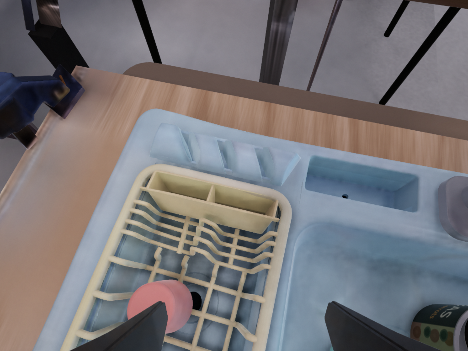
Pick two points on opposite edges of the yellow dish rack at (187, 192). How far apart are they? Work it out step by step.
Real span ≈ 13.1 cm
Edge pixels: (101, 255), (276, 290)
Span in pixels = √((276 − 101)² + (290 − 255)²) = 178 px
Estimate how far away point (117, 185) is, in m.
0.239
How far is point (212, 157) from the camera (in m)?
0.229
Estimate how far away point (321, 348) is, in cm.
23.8
